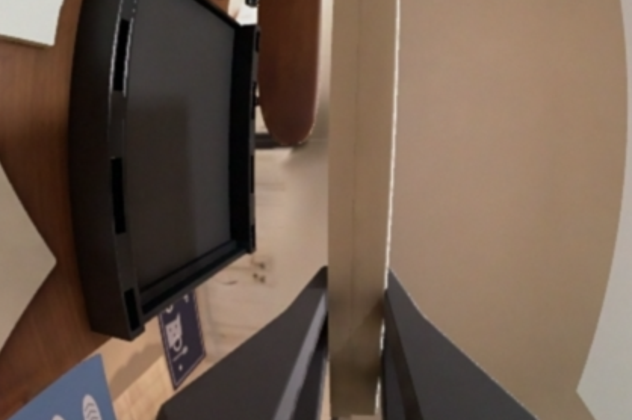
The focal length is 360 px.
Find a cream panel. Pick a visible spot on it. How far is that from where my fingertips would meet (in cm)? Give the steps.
Where the fingertips would meet: pixel (356, 280), depth ≈ 12.0 cm
Cream panel: pixel (368, 64), depth ≈ 7.8 cm
Ahead = object depth − fingertip depth = 7.8 − 12.0 = -4.2 cm
Right of the fingertips ≈ 0.3 cm
Down from the fingertips ≈ -5.6 cm
Straight-line distance = √(ahead² + right² + down²) = √((-4.2)² + 0.3² + (-5.6)²) = 7.0 cm
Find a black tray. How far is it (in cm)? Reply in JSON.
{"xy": [177, 79], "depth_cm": 35.2}
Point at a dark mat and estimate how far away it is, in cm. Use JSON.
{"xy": [185, 355], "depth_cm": 164.2}
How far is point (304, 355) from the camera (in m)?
0.070
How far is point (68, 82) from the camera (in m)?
0.218
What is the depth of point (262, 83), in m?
0.648
